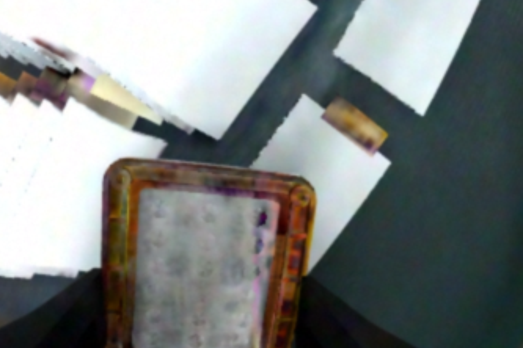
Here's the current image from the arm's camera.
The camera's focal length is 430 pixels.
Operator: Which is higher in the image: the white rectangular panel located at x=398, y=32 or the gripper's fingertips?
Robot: the white rectangular panel located at x=398, y=32
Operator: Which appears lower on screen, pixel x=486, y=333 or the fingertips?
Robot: pixel x=486, y=333
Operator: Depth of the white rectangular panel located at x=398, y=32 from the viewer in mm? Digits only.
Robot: 139
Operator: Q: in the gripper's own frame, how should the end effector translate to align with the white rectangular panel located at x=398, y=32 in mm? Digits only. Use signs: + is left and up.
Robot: [-70, 64]
